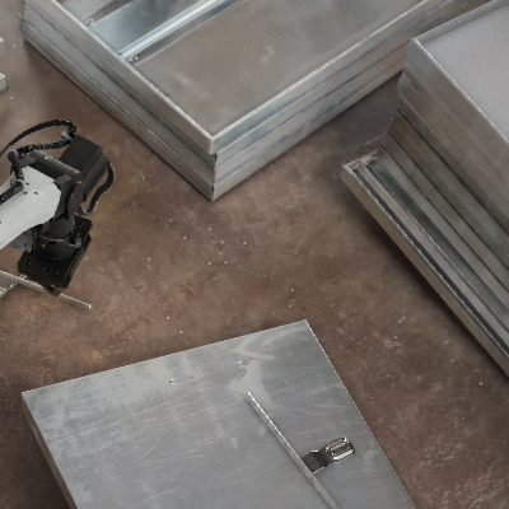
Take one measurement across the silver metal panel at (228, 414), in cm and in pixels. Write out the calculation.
Physical span ~ 45.1 cm
Edges: (24, 414), (361, 414)
Span in pixels = 361 - 24 = 337 px
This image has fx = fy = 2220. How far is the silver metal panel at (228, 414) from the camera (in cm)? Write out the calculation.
Distance from the camera = focal length * physical span / span in pixels = 2220 * 45.1 / 337 = 297.1 cm
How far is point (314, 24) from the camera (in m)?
3.268
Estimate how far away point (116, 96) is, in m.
3.238
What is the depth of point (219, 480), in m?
2.824
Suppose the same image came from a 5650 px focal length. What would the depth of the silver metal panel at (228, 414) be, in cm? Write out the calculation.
Distance from the camera = focal length * physical span / span in pixels = 5650 * 45.1 / 337 = 756.1 cm
